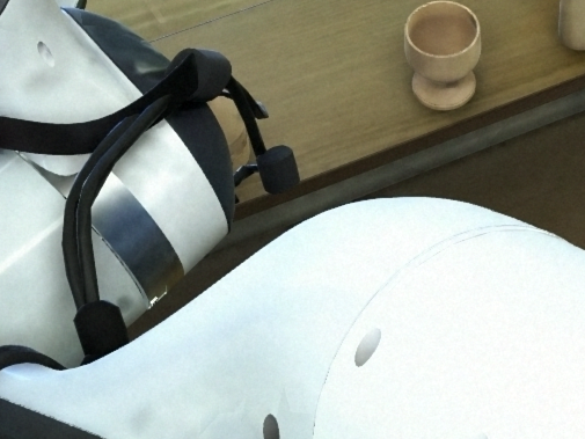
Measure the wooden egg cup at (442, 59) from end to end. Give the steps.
Real size ≈ 7.0 cm
Endpoints: (442, 1), (442, 109)
Size in pixels = 109 - 1 = 108 px
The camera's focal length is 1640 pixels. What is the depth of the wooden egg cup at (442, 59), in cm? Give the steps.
Distance from the camera = focal length * real size / size in pixels = 1640 * 7.0 / 108 = 106.3 cm
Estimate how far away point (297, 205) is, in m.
1.151
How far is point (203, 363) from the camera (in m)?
0.467
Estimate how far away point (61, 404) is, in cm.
50.1
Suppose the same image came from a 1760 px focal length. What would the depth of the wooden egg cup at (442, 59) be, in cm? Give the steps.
Distance from the camera = focal length * real size / size in pixels = 1760 * 7.0 / 108 = 114.1 cm
